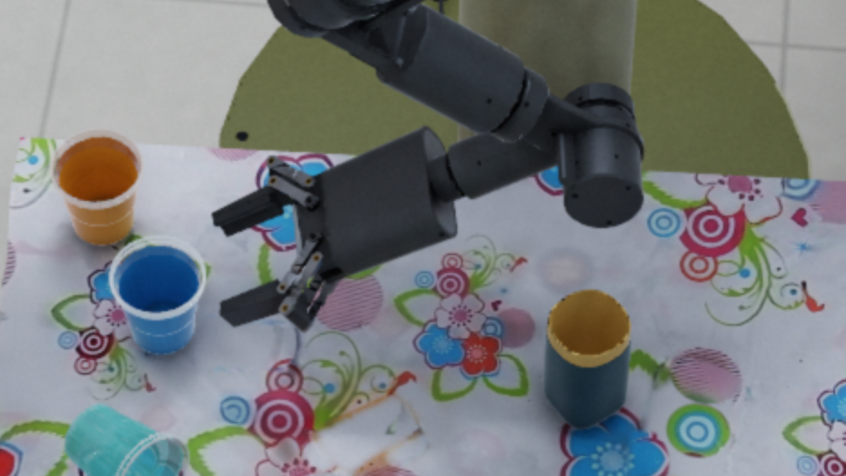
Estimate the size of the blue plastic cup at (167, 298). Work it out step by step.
Physical span ≈ 9.6 cm
Opposite edges: (139, 239), (188, 341)
Span in the image = √((188 − 139)² + (341 − 239)²) = 113 px
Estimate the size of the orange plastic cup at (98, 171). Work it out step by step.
Physical span ≈ 9.7 cm
Opposite edges: (80, 132), (128, 234)
Span in the image = √((128 − 80)² + (234 − 132)²) = 113 px
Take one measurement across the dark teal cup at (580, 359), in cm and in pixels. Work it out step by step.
Physical span ≈ 6.8 cm
Opposite edges: (544, 359), (630, 359)
Span in the image = 630 − 544 = 86 px
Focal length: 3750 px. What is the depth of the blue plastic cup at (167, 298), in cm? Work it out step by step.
Distance = focal length × physical span / span in the image = 3750 × 9.6 / 113 = 318.6 cm
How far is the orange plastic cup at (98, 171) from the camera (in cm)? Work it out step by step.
Distance = focal length × physical span / span in the image = 3750 × 9.7 / 113 = 321.9 cm
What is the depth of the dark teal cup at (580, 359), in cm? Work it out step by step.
Distance = focal length × physical span / span in the image = 3750 × 6.8 / 86 = 296.5 cm
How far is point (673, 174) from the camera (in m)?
3.14
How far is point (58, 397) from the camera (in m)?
3.05
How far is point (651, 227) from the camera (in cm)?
311.2
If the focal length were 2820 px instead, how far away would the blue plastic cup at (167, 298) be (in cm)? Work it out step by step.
Distance = focal length × physical span / span in the image = 2820 × 9.6 / 113 = 239.6 cm
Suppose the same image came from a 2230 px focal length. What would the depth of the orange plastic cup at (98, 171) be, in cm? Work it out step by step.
Distance = focal length × physical span / span in the image = 2230 × 9.7 / 113 = 191.4 cm
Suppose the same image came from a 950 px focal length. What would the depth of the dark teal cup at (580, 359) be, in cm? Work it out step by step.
Distance = focal length × physical span / span in the image = 950 × 6.8 / 86 = 75.1 cm
